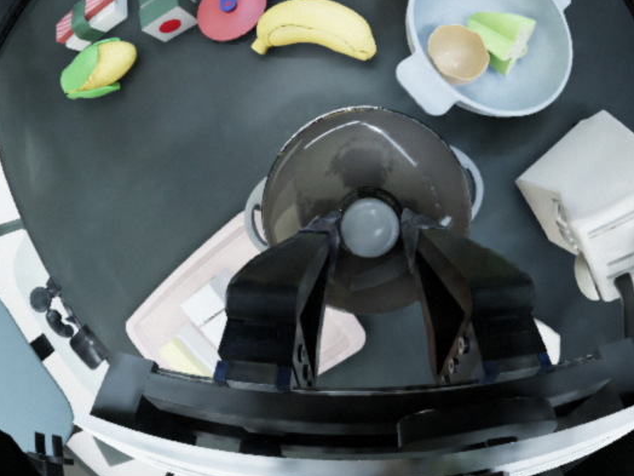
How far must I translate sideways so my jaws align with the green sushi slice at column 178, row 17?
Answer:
0.143 metres left, more or less.
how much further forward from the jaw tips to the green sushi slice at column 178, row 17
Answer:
Estimated 0.115 metres.
